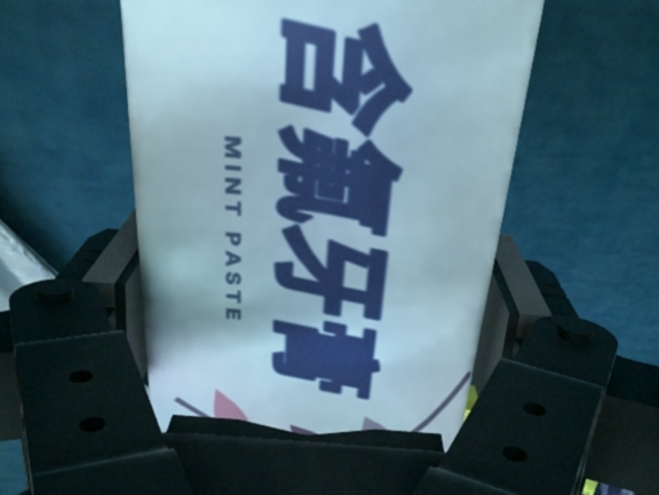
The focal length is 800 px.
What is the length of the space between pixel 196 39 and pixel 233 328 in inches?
1.87

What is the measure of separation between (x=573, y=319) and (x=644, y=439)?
19mm

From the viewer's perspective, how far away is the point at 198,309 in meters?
0.130

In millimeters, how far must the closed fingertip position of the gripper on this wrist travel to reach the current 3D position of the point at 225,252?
35

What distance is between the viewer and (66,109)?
27.7 cm

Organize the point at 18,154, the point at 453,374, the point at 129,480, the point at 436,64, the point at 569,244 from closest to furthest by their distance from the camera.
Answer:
the point at 129,480 < the point at 436,64 < the point at 453,374 < the point at 18,154 < the point at 569,244

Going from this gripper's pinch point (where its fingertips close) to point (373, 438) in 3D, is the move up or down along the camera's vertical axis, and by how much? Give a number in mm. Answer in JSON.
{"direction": "down", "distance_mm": 17}

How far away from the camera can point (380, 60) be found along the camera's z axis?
10.8 centimetres

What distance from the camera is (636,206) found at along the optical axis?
297 millimetres

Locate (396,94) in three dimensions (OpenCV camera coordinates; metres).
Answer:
(0.009, -0.021, 0.111)

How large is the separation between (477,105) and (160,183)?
0.155 ft

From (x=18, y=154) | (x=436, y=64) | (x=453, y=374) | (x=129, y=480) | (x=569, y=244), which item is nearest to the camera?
(x=129, y=480)

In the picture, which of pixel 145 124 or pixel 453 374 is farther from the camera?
pixel 453 374

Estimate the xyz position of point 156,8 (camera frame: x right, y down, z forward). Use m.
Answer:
(-0.023, -0.031, 0.106)

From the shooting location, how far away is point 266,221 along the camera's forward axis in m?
0.121

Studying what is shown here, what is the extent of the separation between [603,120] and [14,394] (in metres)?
0.215

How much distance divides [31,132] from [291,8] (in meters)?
0.208

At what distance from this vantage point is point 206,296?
0.129 metres

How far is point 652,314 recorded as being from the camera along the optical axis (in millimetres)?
348

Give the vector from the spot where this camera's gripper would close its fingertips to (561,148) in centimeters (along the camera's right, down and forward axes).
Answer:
(8.2, -3.9, 12.0)

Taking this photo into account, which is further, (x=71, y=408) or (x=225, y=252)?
(x=225, y=252)

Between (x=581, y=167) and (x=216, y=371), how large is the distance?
0.189 m

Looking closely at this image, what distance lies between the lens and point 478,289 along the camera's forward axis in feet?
0.416

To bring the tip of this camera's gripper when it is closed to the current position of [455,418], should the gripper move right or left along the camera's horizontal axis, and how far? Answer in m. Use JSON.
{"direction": "right", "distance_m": 0.024}

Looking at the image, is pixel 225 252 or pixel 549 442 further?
pixel 225 252

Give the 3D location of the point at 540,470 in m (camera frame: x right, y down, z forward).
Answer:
(0.020, 0.021, 0.076)

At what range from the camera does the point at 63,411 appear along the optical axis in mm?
80
